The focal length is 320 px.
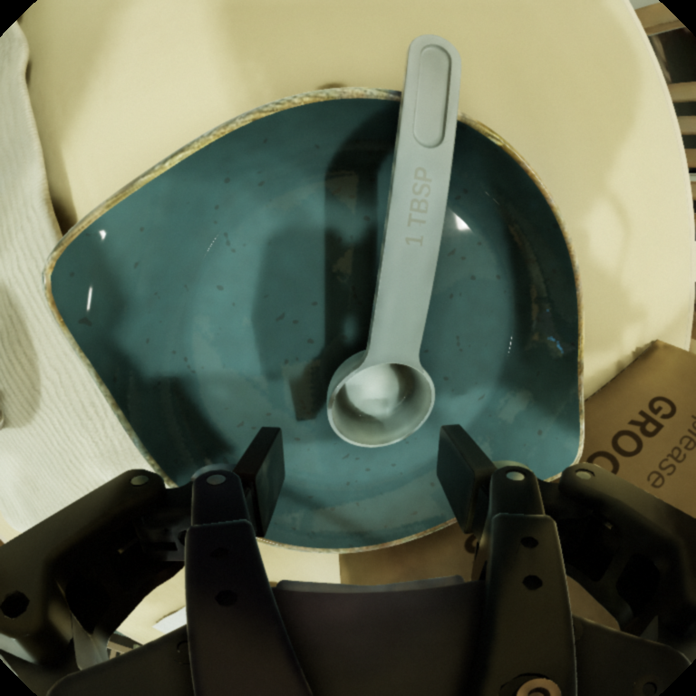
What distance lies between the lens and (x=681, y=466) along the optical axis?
0.328ft

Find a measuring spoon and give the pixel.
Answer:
(387, 410)

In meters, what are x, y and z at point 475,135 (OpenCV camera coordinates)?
(0.041, -0.068, 0.082)

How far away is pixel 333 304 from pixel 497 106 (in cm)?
12.1

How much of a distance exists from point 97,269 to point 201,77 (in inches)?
3.46

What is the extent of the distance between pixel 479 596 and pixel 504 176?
12.0 cm

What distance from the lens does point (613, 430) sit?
0.15m

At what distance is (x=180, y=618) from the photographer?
0.654 ft

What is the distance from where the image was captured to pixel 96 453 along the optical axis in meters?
0.12

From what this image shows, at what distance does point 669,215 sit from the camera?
14.3 centimetres

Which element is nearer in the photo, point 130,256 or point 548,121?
point 130,256

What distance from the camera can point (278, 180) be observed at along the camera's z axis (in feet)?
0.33

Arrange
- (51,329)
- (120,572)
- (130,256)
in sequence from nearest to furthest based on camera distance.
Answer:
(120,572)
(130,256)
(51,329)

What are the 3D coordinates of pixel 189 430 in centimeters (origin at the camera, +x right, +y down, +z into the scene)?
(-6.6, 3.4, 12.0)

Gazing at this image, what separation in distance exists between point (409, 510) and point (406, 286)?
11.3cm

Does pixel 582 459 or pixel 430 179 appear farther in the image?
pixel 582 459

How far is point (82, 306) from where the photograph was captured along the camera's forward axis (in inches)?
2.76

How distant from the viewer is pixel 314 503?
0.15 meters
